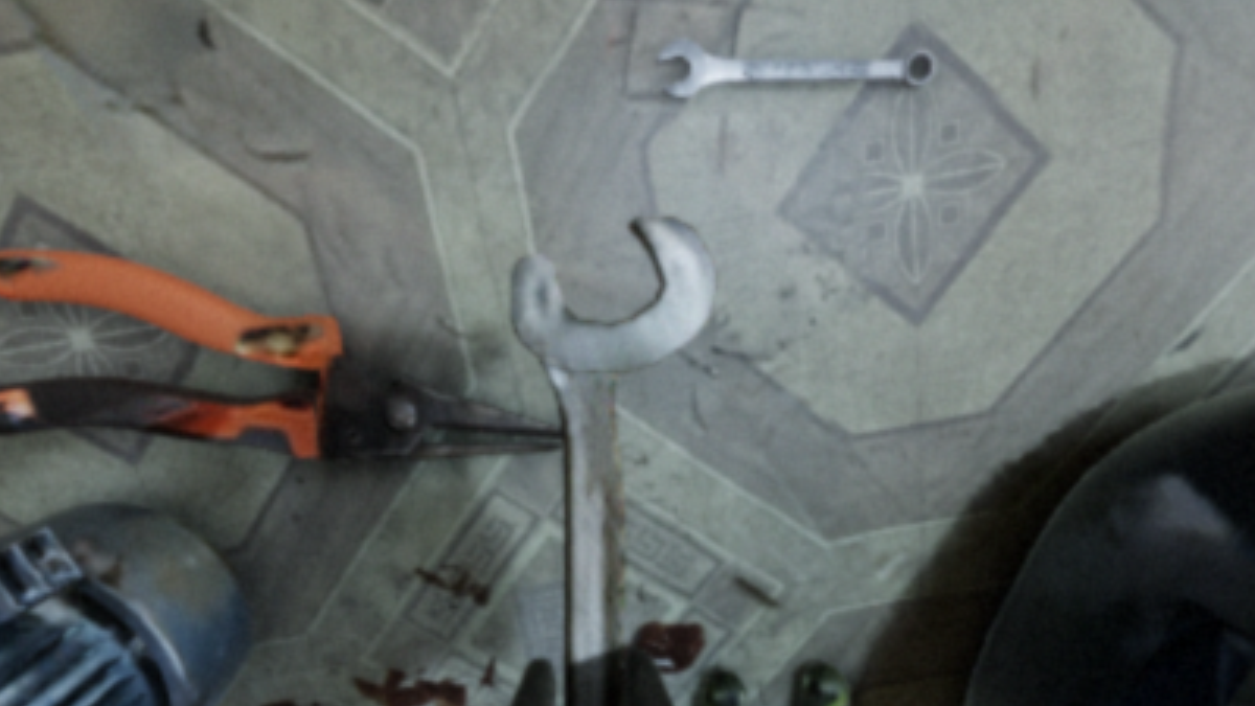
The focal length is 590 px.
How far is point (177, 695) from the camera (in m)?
0.231
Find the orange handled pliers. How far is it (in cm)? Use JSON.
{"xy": [390, 422], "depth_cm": 24.8}
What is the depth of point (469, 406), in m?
0.251
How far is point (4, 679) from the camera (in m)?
0.183
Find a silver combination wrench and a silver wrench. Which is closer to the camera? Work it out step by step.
Silver combination wrench: pixel (701, 76), depth ≈ 22.6 cm
Silver wrench: pixel (591, 437), depth ≈ 8.8 cm
Compare the depths: 8.8 < 22.6
Closer to the camera: silver wrench
